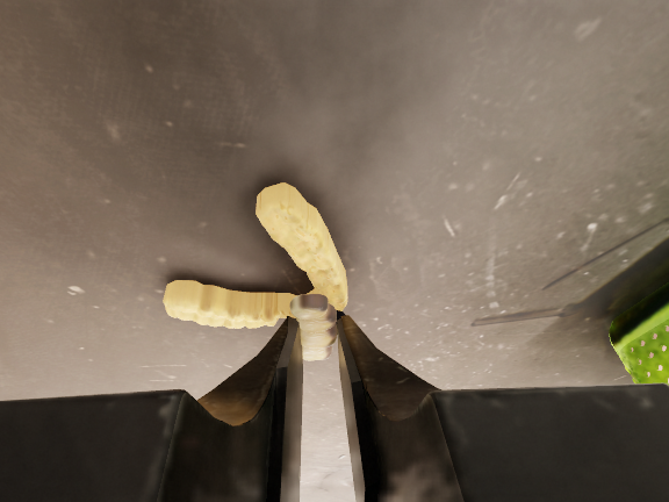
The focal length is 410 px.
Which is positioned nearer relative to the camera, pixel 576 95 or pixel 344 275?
pixel 576 95

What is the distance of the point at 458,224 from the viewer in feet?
0.463

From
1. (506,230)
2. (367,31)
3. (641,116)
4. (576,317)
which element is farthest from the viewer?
(576,317)

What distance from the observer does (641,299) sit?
0.180 metres

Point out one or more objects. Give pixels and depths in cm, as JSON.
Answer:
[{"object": "dental bridge", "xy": [322, 328], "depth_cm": 13.9}, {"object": "yellow dental arch model", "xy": [294, 220], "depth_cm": 11.7}]

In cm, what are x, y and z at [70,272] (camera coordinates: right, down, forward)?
(-9.8, 0.8, 14.4)

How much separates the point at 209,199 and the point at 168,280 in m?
0.045

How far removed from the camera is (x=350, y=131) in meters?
0.112

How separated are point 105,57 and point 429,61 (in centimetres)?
7.7

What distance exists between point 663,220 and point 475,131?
81 mm

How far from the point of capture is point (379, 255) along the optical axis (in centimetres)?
14.9

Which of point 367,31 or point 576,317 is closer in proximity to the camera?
point 367,31

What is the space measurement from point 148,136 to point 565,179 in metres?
0.123

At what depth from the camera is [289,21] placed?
0.091 m

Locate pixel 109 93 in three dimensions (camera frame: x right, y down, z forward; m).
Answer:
(-0.056, -0.040, 0.098)

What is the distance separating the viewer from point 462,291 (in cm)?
16.8

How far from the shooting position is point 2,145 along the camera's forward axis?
10.6 centimetres

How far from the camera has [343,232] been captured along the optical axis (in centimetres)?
14.0
